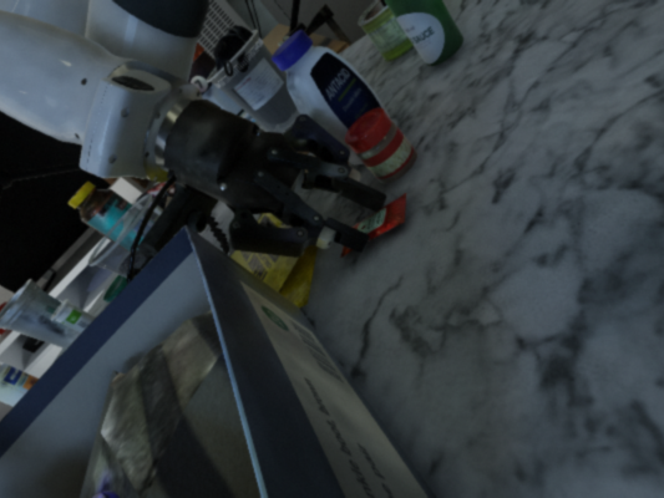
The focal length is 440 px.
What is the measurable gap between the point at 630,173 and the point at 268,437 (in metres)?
0.231

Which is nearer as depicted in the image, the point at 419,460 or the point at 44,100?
the point at 419,460

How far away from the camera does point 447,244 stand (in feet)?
0.979

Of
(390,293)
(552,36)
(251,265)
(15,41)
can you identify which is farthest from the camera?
(251,265)

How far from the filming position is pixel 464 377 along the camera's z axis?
227 millimetres

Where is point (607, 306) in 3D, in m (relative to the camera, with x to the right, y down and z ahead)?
(0.128, 0.027, 0.198)

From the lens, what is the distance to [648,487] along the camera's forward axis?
5.90 inches

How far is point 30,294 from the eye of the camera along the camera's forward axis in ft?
2.503

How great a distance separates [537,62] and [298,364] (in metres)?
0.321

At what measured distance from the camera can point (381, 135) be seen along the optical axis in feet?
1.223

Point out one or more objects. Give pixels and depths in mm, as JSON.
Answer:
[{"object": "red jar", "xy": [395, 145], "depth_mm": 381}, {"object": "red sachet", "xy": [393, 214], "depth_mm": 353}, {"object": "green bottle", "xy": [445, 36], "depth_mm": 468}]

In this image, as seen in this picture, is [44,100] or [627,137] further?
[44,100]

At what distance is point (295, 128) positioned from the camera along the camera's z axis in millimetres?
381

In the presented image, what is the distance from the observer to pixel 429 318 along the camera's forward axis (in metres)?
0.269

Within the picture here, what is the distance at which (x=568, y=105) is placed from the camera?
0.302 meters

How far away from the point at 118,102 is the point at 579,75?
32.1 centimetres

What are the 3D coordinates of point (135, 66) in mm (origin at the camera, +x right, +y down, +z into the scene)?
(-153, -142, 347)

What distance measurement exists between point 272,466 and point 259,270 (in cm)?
34.5
